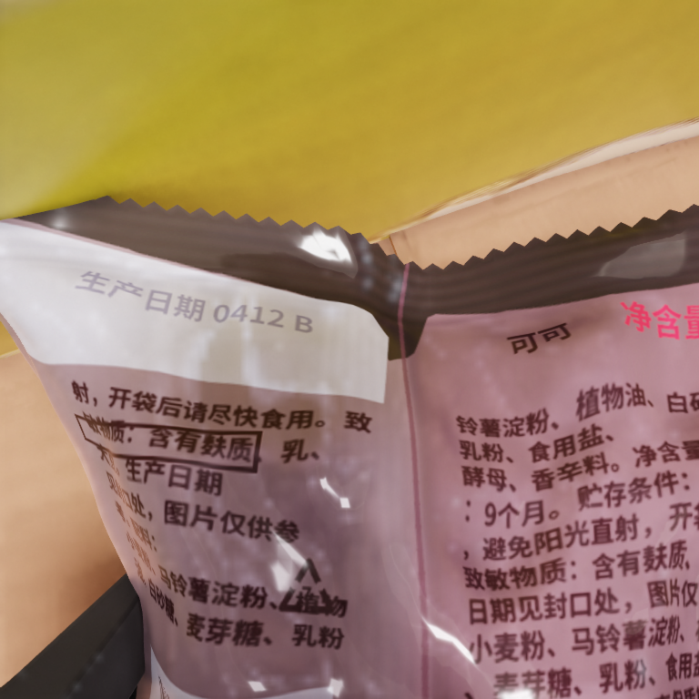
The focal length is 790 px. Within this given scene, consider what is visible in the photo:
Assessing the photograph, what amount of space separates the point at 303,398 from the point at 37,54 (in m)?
0.041

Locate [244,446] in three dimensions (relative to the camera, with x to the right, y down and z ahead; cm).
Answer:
(-1.1, 1.0, 8.0)

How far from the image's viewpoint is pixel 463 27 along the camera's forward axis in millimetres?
87

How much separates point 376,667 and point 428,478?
0.061 feet

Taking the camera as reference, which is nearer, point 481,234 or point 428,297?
point 428,297

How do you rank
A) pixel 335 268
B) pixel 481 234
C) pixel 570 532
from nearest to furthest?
1. pixel 570 532
2. pixel 335 268
3. pixel 481 234

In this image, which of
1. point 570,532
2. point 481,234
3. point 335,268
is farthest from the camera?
point 481,234

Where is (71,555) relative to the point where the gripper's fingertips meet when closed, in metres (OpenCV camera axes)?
(-0.069, 0.014, 0.063)

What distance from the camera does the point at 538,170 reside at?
0.164 m

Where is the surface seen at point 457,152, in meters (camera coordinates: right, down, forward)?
(0.018, -0.033, 0.133)

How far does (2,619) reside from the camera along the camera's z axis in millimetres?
172

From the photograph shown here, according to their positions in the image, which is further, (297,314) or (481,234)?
(481,234)

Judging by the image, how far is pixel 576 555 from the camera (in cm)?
7.8

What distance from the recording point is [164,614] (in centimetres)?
8.1

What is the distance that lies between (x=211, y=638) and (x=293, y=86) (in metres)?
0.058

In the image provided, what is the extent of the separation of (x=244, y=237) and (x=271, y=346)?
1.8 cm

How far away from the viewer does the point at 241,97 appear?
0.276ft

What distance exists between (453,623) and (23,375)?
0.431 feet

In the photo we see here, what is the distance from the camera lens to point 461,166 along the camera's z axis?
0.465 feet

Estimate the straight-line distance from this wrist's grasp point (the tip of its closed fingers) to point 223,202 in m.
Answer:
0.059

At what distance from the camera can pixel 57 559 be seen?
0.173 m

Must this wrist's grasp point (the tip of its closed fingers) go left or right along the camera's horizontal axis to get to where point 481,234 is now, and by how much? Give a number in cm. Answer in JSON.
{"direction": "right", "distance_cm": 2.1}

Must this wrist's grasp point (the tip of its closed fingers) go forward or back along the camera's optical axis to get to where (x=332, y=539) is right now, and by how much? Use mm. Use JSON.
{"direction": "back", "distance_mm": 32}

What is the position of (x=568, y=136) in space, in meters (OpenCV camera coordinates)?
(0.041, -0.040, 0.148)

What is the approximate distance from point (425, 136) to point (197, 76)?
0.165 ft

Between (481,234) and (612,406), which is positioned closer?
(612,406)

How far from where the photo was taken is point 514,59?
0.102 meters
